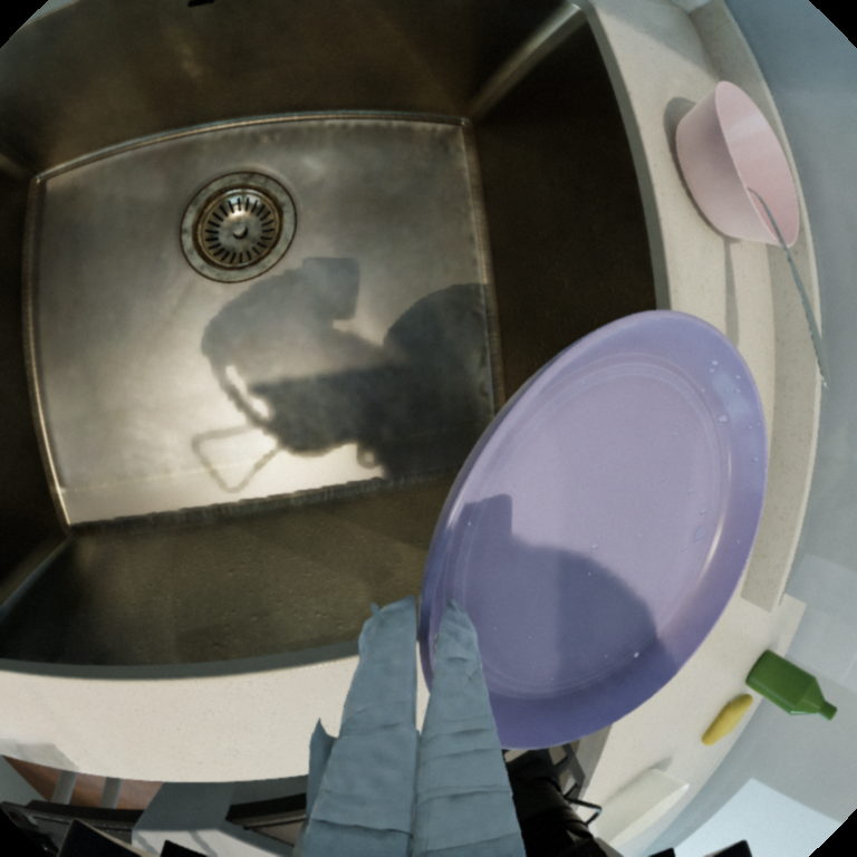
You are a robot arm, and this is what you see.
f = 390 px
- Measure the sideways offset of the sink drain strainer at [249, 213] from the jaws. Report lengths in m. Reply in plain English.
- The TCP must translate sideways to align with the sink drain strainer at [249, 213], by 0.170 m to the left.
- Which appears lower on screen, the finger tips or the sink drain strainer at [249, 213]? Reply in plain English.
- The finger tips are lower in the picture.
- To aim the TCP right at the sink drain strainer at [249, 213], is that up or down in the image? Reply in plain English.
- Going by the hand-eye camera, the hand must shift toward the sink drain strainer at [249, 213] up.
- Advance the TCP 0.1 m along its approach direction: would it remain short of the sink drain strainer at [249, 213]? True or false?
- True
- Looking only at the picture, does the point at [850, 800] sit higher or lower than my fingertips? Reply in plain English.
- The point at [850, 800] is lower in the picture.
